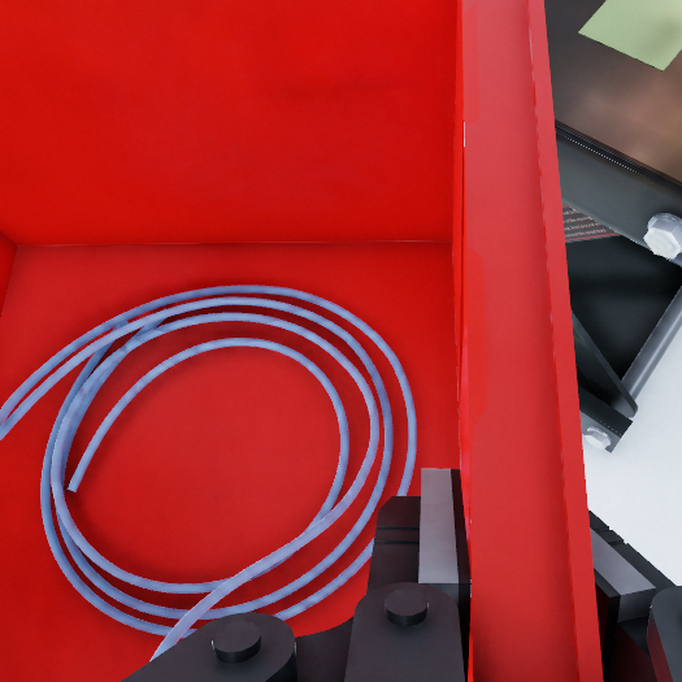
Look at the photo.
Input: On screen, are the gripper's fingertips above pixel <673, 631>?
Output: Yes
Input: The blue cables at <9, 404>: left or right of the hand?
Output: Left
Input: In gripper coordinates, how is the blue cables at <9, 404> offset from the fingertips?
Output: Left: 5.8 inches, down: 0.6 inches, forward: 4.3 inches
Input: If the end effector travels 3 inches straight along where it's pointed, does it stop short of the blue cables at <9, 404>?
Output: Yes
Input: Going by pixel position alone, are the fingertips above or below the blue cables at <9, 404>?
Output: Below
